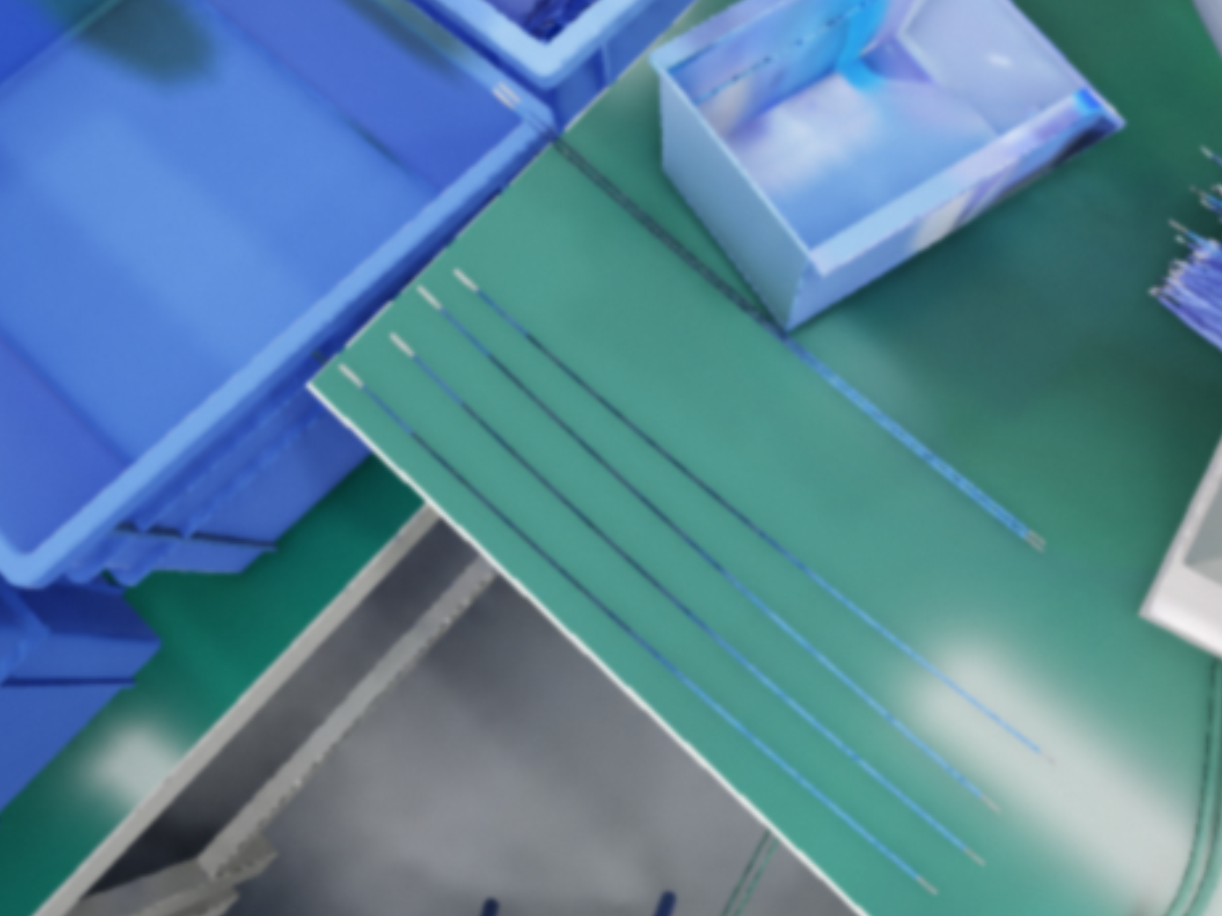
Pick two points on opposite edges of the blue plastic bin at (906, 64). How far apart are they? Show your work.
True size ≈ 18.8 cm
Opposite edges: (694, 211), (1017, 8)
Size in the image = √((1017 - 694)² + (211 - 8)²) = 381 px
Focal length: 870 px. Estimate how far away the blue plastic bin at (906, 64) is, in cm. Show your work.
Distance from the camera = focal length × true size / size in the image = 870 × 18.8 / 381 = 42.9 cm
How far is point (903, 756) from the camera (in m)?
0.386
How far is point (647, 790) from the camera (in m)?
1.167
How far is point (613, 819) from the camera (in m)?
1.161
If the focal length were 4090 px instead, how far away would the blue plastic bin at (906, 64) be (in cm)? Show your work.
Distance from the camera = focal length × true size / size in the image = 4090 × 18.8 / 381 = 201.8 cm
